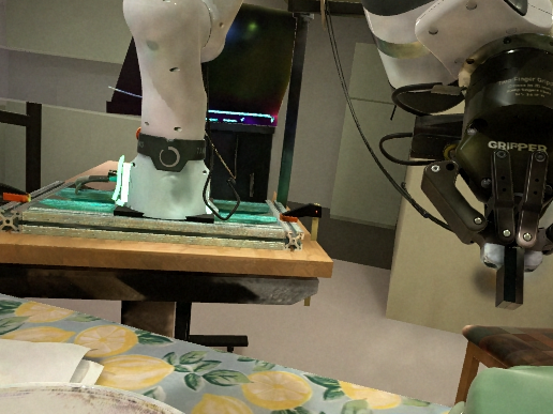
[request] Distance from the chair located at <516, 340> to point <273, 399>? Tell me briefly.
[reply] About 123.9 centimetres, straight-line.
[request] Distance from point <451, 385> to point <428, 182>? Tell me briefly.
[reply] About 192.4 centimetres, straight-line.
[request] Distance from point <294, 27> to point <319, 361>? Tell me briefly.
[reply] About 147.3 centimetres, straight-line.
